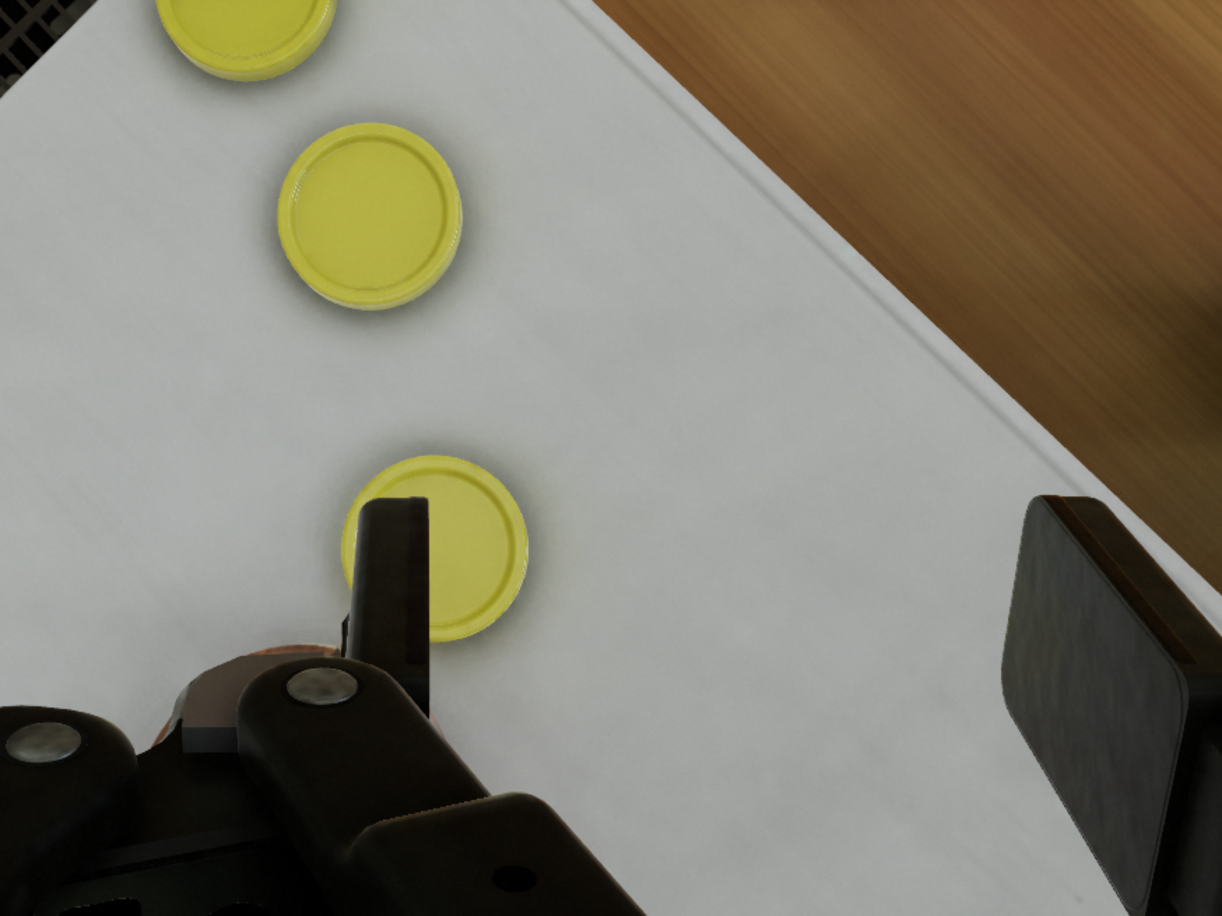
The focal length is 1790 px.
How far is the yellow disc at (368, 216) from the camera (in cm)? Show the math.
Actual span ≈ 3.2 cm
Opposite edges: (304, 281), (436, 150)
Apparent span = √((436 − 304)² + (281 − 150)²) = 186 px
Depth = focal length × actual span ÷ apparent span = 1790 × 3.2 ÷ 186 = 30.8 cm
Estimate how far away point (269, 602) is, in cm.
31.5
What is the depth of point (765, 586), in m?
0.307
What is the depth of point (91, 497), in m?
0.320
